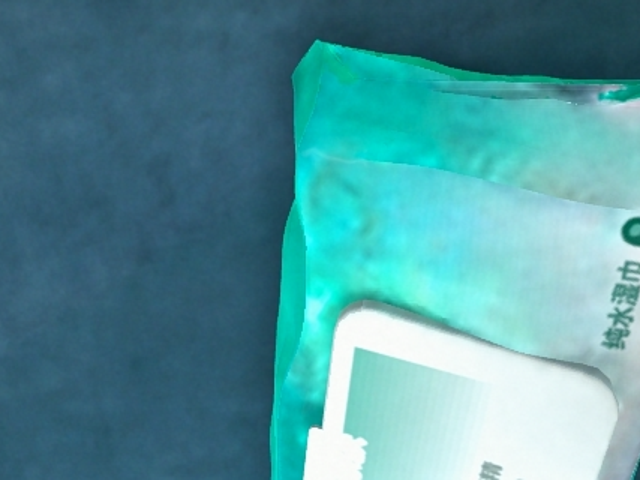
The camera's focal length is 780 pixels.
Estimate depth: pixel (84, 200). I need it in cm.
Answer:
roughly 22.8cm
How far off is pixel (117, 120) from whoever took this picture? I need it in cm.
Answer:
roughly 21.5cm
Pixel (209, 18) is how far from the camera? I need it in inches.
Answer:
roughly 7.8in
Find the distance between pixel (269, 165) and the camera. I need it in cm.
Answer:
roughly 21.2cm
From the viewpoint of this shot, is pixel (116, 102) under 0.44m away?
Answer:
yep
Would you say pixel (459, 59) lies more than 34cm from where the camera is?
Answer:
nope
